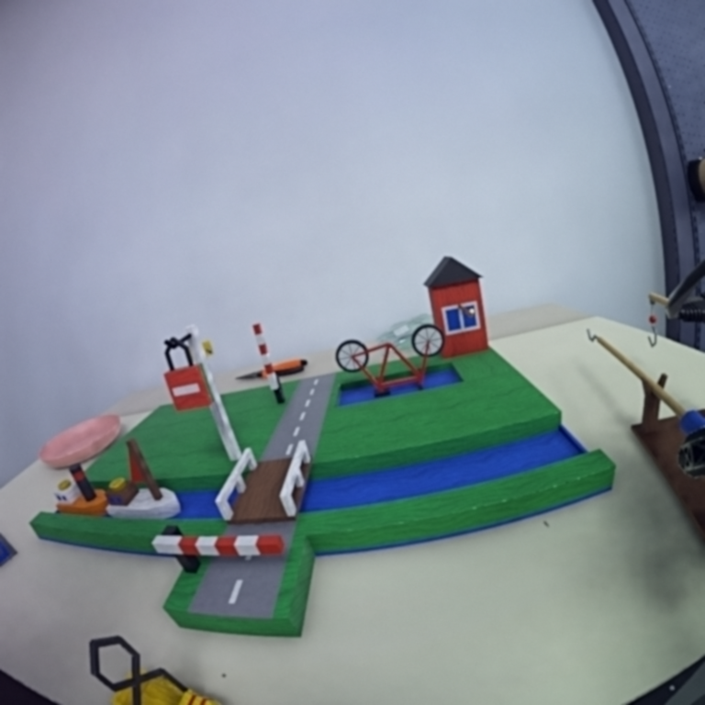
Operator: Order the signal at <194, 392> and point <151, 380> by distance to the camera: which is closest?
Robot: signal at <194, 392>
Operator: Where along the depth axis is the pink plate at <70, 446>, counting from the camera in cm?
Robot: 55.8
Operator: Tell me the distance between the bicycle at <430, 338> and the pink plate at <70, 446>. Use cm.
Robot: 70.4
